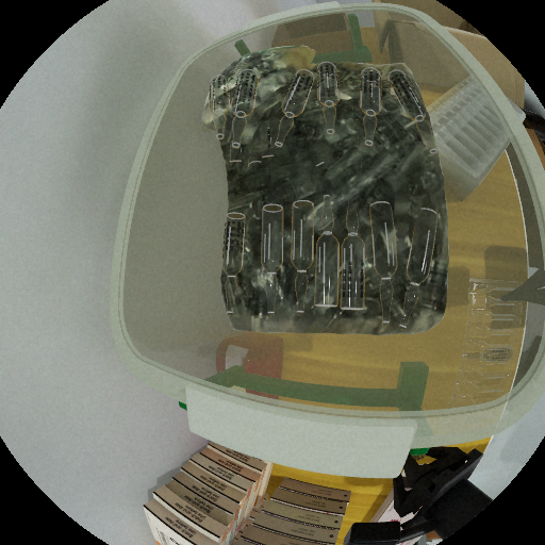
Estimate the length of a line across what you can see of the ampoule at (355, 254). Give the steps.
True size ≈ 1.6 cm
Endpoints: (341, 254), (365, 254)
Size in the image = 365 - 341 = 24 px
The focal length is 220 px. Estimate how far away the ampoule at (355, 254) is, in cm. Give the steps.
Depth = focal length · true size / size in the image = 220 · 1.6 / 24 = 14.7 cm
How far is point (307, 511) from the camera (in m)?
0.165
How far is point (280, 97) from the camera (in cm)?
14.0
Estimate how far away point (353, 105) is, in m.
0.124
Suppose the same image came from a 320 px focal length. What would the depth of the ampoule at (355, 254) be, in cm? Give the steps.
Depth = focal length · true size / size in the image = 320 · 1.6 / 24 = 21.3 cm
